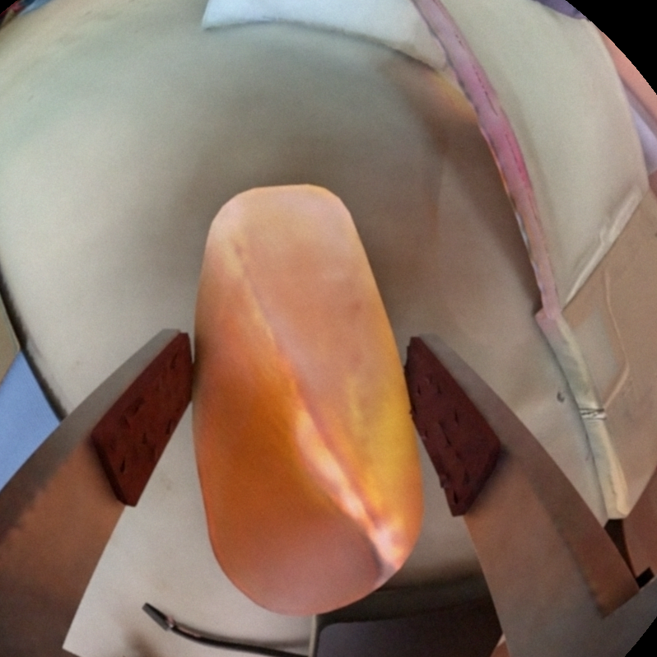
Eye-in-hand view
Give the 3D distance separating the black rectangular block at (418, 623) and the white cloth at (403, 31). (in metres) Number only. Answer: 0.317
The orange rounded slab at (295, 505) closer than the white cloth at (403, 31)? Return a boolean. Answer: True
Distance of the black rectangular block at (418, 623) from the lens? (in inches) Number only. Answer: 3.2
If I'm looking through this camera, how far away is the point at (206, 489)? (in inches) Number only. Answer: 2.5
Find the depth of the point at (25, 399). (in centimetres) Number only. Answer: 9.7
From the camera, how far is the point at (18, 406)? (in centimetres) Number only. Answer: 9.6
